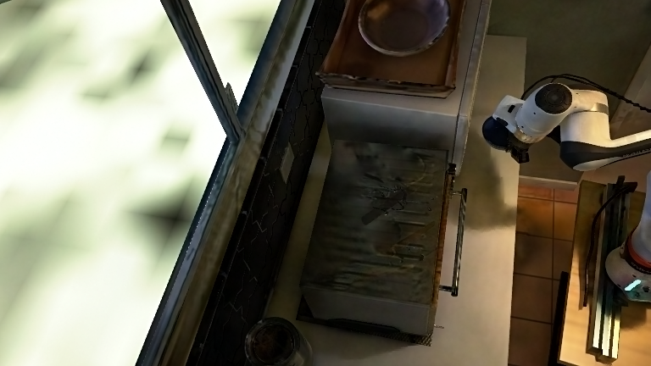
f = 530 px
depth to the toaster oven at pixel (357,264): 1.2 meters
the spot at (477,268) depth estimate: 1.4 meters
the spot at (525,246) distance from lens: 2.4 meters
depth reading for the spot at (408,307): 1.2 meters
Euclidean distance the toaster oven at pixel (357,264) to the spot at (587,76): 1.3 meters
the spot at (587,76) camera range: 1.9 meters
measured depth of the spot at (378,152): 1.4 meters
